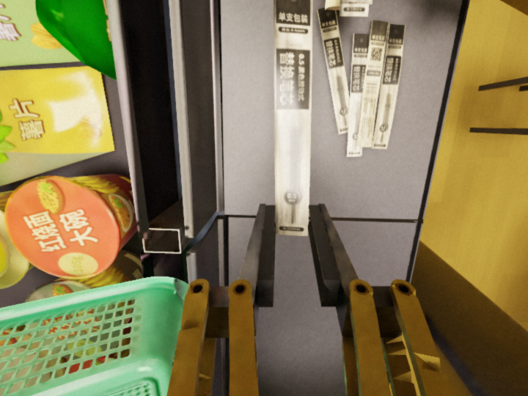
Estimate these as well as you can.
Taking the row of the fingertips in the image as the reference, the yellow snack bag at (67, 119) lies above it.
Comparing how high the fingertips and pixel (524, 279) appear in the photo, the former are higher.
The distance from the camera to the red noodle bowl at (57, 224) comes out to 281 mm.
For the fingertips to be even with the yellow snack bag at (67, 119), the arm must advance 188 mm.
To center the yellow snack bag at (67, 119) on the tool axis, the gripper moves 321 mm left and 38 mm up.
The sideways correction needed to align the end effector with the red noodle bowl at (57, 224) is 294 mm left.
